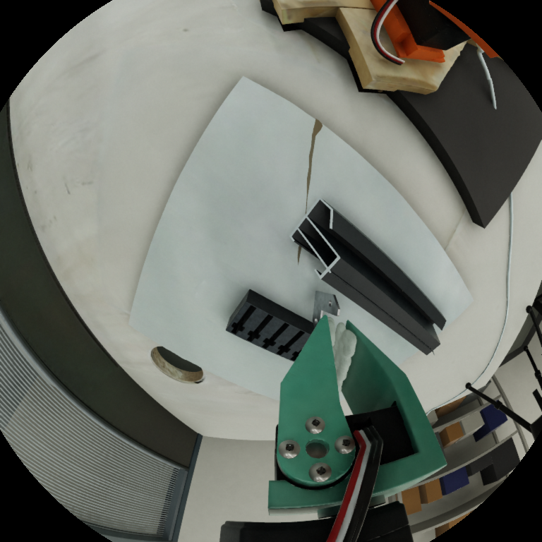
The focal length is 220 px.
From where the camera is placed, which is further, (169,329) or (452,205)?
(169,329)

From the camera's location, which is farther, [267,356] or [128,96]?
[267,356]

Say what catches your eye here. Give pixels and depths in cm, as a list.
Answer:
- black holder [283, 337]: 17.0 cm
- black metal profile rail [346, 245]: 14.4 cm

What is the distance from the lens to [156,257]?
16.3cm

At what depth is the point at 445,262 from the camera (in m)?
0.14

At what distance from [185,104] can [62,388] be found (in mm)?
373

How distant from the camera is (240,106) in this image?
0.11 meters

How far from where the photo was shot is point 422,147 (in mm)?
116

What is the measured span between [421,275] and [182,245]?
19.6 cm

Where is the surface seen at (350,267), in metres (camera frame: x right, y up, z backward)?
(0.048, 0.002, -0.124)

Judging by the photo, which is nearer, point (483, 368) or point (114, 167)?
point (114, 167)

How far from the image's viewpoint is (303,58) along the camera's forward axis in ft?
0.31

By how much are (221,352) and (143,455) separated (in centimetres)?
34.8

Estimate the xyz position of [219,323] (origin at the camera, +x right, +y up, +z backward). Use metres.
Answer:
(-0.047, -0.048, -0.192)

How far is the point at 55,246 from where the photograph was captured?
185 millimetres

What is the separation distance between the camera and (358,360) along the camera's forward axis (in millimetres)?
84

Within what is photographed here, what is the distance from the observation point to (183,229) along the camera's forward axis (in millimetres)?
149

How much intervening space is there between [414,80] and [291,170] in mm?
104
